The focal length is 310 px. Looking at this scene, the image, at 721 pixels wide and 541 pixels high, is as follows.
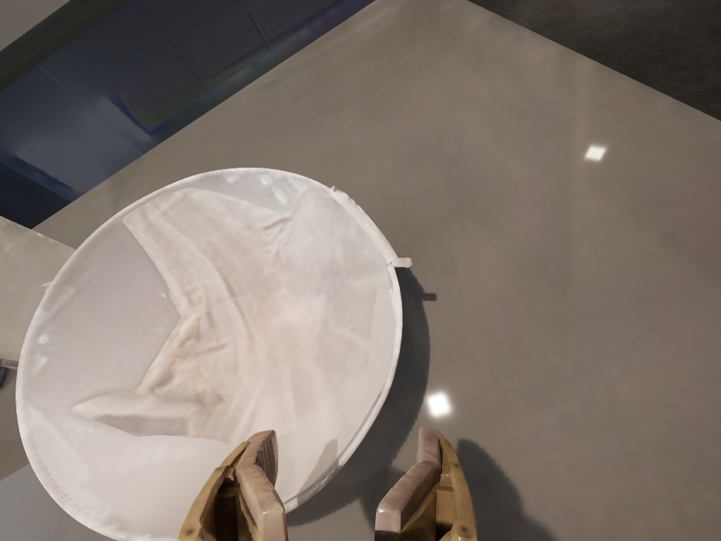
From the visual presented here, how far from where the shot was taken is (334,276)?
0.34 m

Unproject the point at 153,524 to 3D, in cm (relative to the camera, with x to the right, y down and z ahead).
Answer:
(-14.0, 17.2, 21.2)

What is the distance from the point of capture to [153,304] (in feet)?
1.12

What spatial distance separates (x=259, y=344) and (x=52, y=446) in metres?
0.17

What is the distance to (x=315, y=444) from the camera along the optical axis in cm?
25.6

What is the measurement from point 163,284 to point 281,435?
0.21 meters

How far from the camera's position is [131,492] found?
233 mm

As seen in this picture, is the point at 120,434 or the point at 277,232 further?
the point at 277,232

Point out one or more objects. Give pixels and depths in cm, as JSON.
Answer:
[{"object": "white bowl", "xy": [113, 484], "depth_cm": 23.5}, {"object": "white cloth", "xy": [225, 260], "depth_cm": 36.9}]

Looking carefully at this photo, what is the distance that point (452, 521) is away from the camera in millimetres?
130

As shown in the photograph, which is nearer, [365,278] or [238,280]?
[365,278]

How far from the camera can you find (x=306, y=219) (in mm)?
343

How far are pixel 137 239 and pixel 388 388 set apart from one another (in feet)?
0.97

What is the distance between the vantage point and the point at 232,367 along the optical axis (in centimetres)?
34.6

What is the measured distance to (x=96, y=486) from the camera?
9.01 inches

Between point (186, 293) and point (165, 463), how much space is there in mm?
168

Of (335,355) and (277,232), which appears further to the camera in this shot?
(277,232)

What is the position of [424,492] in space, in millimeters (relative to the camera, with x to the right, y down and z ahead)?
(26, 89, 126)
